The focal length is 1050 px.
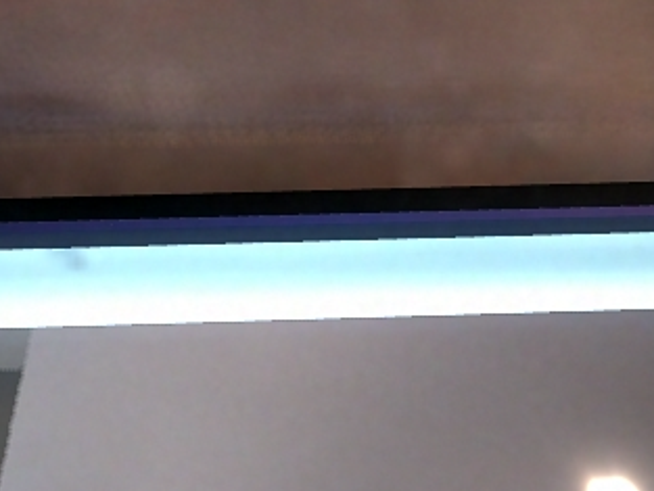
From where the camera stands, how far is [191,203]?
0.451 meters

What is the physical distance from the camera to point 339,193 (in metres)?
0.466

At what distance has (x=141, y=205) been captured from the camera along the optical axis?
44.7 cm

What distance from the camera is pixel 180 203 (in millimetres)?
450

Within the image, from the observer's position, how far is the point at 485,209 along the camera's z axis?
45.7 cm

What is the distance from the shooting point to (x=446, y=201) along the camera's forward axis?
0.463 m
